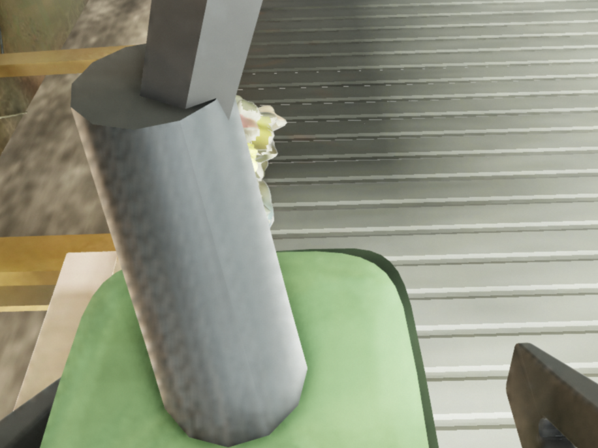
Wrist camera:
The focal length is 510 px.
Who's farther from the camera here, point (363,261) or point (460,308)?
point (460,308)
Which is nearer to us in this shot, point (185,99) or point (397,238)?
point (185,99)
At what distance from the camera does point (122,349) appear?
64 millimeters
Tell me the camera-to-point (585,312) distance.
1480 millimeters
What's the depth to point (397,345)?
64 millimeters
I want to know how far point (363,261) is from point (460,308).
1512 millimeters
